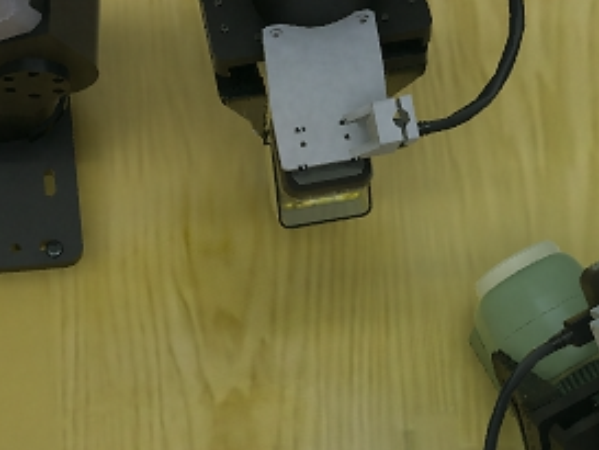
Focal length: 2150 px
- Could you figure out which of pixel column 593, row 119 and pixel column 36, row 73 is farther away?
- Pixel column 593, row 119 is the farther one.
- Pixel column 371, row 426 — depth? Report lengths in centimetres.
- Somewhere near 112.6 cm.
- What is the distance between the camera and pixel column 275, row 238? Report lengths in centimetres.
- 115.5 cm or so.
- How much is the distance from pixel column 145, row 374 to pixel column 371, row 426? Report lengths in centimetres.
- Roughly 12.1 cm in a straight line.
